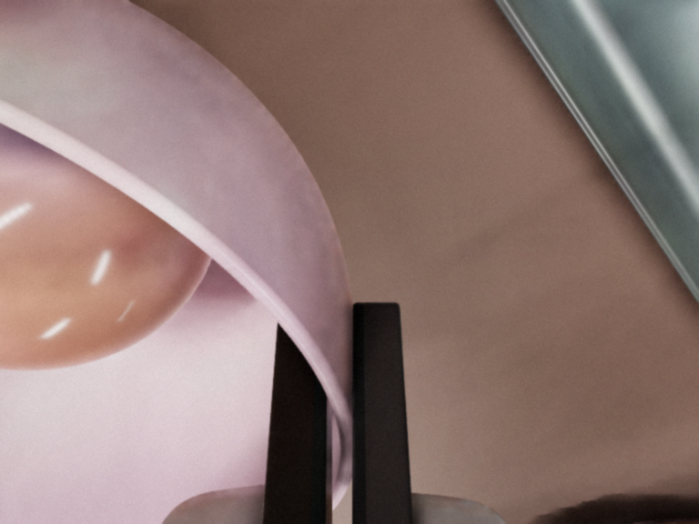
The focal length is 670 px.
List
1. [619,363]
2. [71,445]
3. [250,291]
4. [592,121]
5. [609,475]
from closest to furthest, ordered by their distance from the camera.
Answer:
[250,291]
[71,445]
[592,121]
[619,363]
[609,475]

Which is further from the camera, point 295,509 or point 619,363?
point 619,363

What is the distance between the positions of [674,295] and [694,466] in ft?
0.40

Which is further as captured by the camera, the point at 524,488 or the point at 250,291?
the point at 524,488

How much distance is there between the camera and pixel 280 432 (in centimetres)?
8.0

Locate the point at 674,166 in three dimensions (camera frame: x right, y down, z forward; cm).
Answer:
(9.5, -2.8, 19.6)

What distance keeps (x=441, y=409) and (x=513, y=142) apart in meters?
0.15

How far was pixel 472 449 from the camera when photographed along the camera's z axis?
0.33 m

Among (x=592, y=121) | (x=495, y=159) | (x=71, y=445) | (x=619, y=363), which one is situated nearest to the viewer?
(x=71, y=445)

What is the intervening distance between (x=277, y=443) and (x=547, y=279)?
0.594ft

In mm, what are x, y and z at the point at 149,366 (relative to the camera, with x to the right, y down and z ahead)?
(-46, 24, 155)

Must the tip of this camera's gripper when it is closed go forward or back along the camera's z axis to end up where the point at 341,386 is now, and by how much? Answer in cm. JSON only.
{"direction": "back", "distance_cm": 2.2}

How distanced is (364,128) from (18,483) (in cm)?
13.2

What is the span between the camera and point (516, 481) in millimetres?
344

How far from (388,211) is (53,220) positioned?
15.9cm

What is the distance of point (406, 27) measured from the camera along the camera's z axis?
0.596ft

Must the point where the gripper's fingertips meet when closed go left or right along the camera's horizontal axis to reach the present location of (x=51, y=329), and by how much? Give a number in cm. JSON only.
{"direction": "left", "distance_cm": 3.6}

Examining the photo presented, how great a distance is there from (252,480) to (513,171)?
0.13 m

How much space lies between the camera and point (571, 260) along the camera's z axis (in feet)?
0.76

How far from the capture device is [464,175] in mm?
213

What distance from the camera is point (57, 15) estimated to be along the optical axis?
71mm

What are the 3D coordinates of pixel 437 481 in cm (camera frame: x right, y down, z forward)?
(4.7, 11.7, 35.6)

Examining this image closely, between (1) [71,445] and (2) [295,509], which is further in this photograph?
(1) [71,445]

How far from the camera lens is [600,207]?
215 mm

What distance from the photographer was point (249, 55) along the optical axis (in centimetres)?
19.4

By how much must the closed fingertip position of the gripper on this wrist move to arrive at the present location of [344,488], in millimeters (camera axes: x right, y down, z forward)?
(0, 20, -4)

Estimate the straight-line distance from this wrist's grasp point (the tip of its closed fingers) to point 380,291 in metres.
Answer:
0.16
